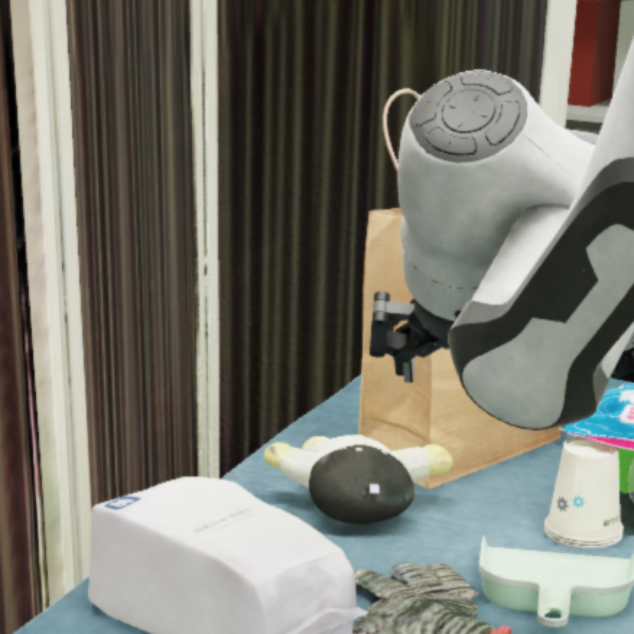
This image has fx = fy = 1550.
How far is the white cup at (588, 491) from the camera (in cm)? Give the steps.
Actual size ~ 6.0 cm
Endpoints: (556, 483), (619, 499)
Size in pixels = sqrt((619 - 556)**2 + (499 - 483)**2) = 65 px
Distance = focal length * actual size / size in pixels = 1550 * 6.0 / 65 = 143.1 cm
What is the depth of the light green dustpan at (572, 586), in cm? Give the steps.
Actual size ~ 12.6 cm
Endpoints: (482, 579), (631, 591)
Size in pixels = sqrt((631 - 482)**2 + (591 - 579)**2) = 149 px
Distance = focal length * actual size / size in pixels = 1550 * 12.6 / 149 = 131.1 cm
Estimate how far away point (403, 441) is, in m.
1.555
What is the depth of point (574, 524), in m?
1.427
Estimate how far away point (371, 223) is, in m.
1.490
